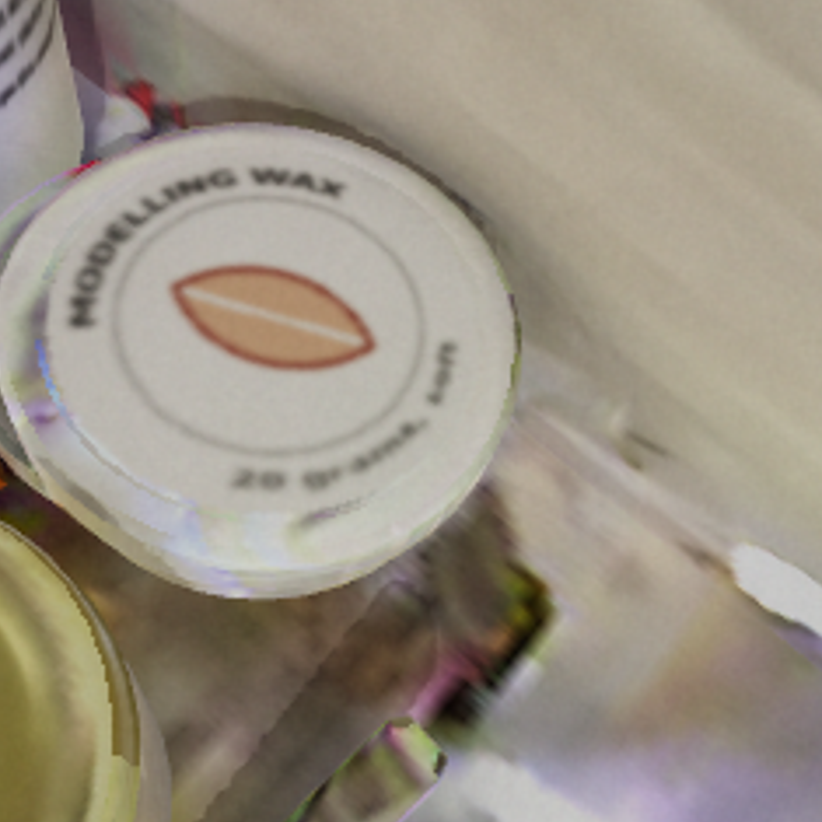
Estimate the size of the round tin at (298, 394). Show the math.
True size ≈ 5.1 cm
Endpoints: (79, 175), (433, 529)
Size in pixels = √((433 - 79)² + (529 - 175)²) = 501 px
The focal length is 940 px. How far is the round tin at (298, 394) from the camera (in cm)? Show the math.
Depth = focal length × true size / size in pixels = 940 × 5.1 / 501 = 9.6 cm
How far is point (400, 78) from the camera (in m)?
0.105
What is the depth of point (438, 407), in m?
0.094
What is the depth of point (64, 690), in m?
0.067
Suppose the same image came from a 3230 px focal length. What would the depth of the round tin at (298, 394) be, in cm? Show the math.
Depth = focal length × true size / size in pixels = 3230 × 5.1 / 501 = 32.9 cm
